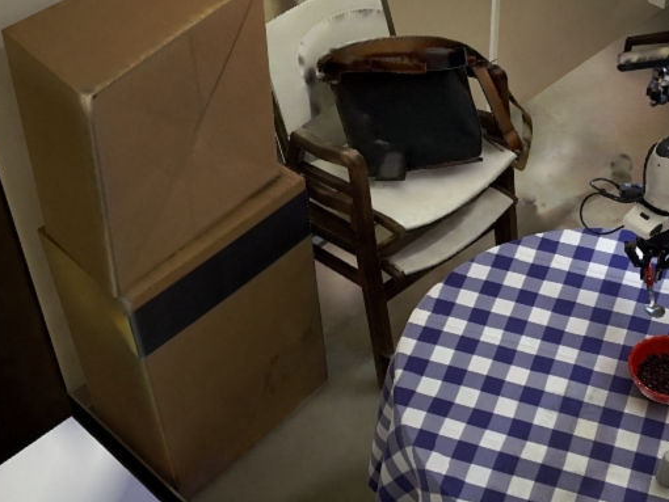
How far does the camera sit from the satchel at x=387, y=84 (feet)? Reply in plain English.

The depth of the satchel at x=387, y=84 is 10.5 feet.

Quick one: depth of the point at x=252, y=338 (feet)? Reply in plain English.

The distance from the camera to the point at x=252, y=338 is 10.0 feet.

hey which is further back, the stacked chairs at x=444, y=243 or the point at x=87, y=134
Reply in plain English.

Seen from the camera, of the stacked chairs at x=444, y=243 and the point at x=87, y=134 the further one is the stacked chairs at x=444, y=243.

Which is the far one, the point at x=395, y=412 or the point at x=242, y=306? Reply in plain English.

Looking at the point at x=395, y=412 and the point at x=242, y=306, the one further back is the point at x=242, y=306.

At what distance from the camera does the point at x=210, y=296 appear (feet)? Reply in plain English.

In this image, the depth of the point at x=210, y=296 is roughly 9.3 feet.

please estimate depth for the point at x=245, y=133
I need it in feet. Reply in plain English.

The estimated depth of the point at x=245, y=133 from the camera is 9.0 feet.

